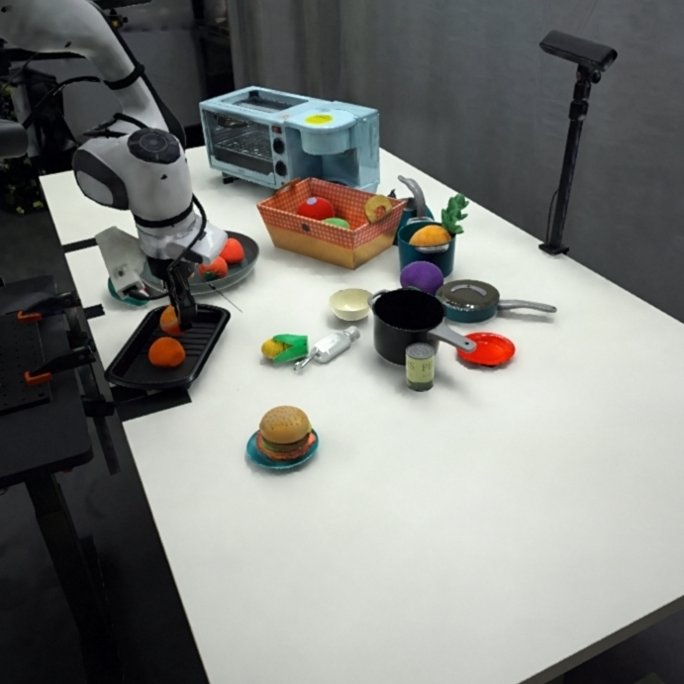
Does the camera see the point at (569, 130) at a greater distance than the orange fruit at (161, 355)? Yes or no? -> Yes.
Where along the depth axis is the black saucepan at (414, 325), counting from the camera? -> It's 1.25 m away.
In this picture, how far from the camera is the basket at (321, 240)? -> I'd say 1.47 m.
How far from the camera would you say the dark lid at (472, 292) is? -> I'd estimate 1.30 m.
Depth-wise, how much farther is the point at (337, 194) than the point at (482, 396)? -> Close to 0.50 m.
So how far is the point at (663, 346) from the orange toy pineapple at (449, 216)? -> Best guess: 0.45 m.
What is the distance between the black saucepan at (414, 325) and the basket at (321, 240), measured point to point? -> I get 0.33 m.
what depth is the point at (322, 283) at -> Maybe 1.44 m.
